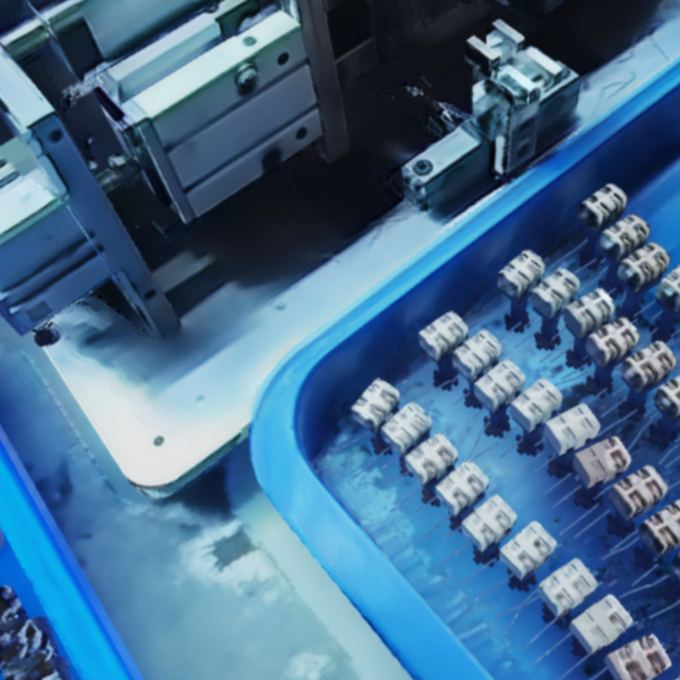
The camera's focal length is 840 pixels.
The spot at pixel [532, 228] sits 38 centimetres from the camera.
From the look of it, the spot at pixel [667, 174] is 43 centimetres from the camera.
From the viewpoint of this photo, the spot at pixel [605, 215] is 37 centimetres away.
From where the picture was taken, the spot at pixel [612, 515] is about 35 centimetres away.
The distance between the lens and the spot at pixel [522, 266] is 36 centimetres.
Seen from the camera, the spot at pixel [386, 521] lies at a depth of 36 centimetres.
Measured in 3D, the distance from the spot at pixel [532, 228] to the spot at pixel [667, 174] is 10 centimetres.
